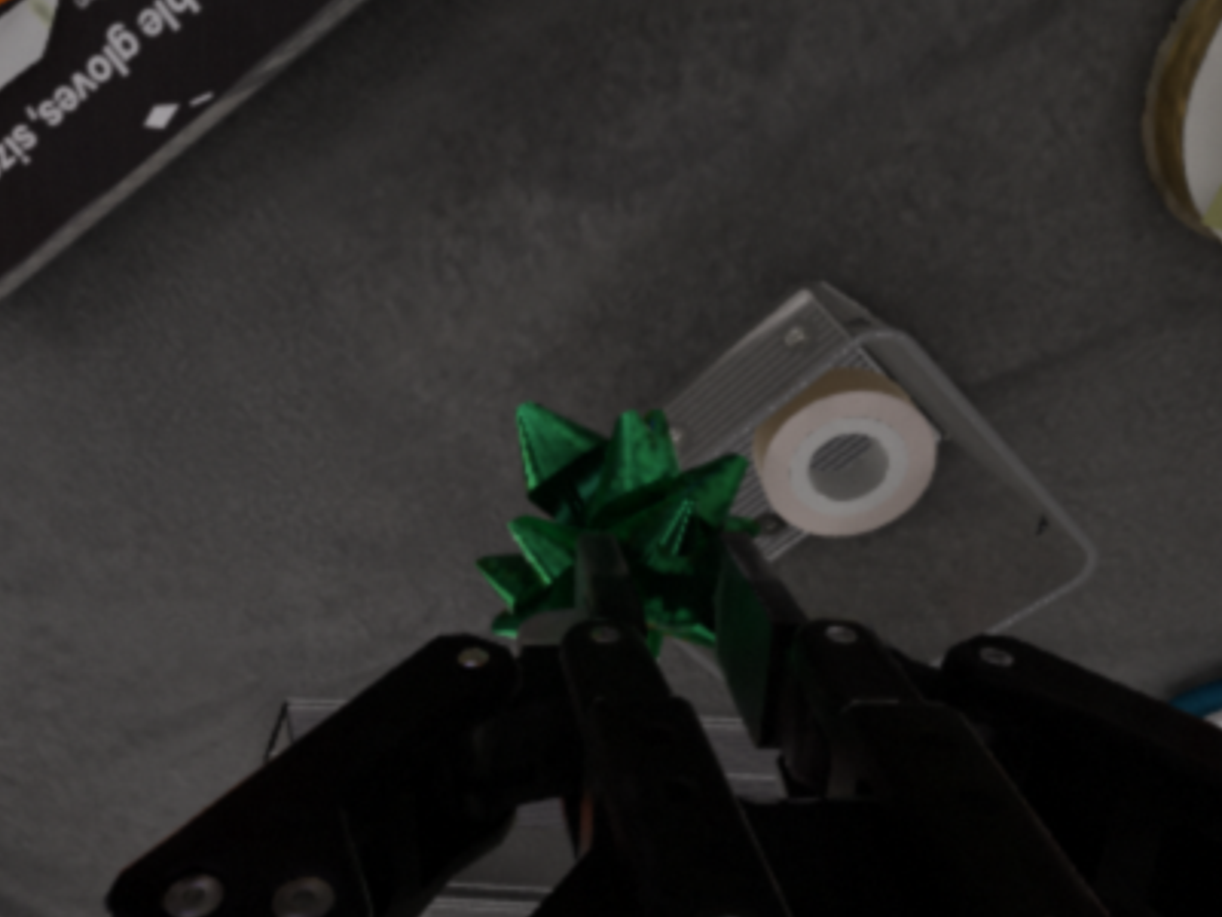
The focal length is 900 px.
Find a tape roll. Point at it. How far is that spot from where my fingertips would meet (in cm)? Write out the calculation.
Where the fingertips would meet: pixel (663, 583), depth ≈ 16.9 cm
Tape roll: pixel (884, 484), depth ≈ 28.9 cm
Forward = object depth - fingertip depth = 28.9 - 16.9 = 12.0 cm
Right of the fingertips ≈ 9.4 cm
Down from the fingertips ≈ -2.0 cm
Total distance = √(forward² + right² + down²) = √(12.0² + 9.4² + (-2.0)²) = 15.4 cm
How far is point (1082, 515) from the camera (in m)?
0.32
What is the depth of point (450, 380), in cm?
30.9
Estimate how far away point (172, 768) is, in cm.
42.5
